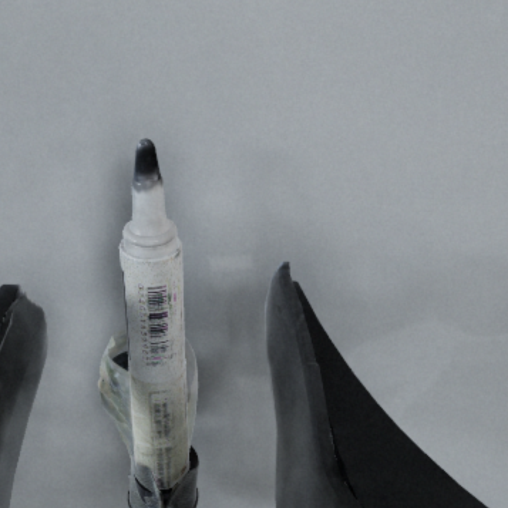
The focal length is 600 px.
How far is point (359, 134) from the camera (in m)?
0.139
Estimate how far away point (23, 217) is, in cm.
15.1
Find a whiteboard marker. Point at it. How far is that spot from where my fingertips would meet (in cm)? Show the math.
Where the fingertips would meet: at (151, 306), depth: about 14.6 cm
Whiteboard marker: at (164, 376), depth: about 15.1 cm
Forward = object depth - fingertip depth = 15.1 - 14.6 = 0.5 cm
Right of the fingertips: about 0.3 cm
Down from the fingertips: about 1.8 cm
Distance = sqrt(forward^2 + right^2 + down^2) = sqrt(0.5^2 + 0.3^2 + 1.8^2) = 1.9 cm
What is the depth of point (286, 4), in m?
0.123
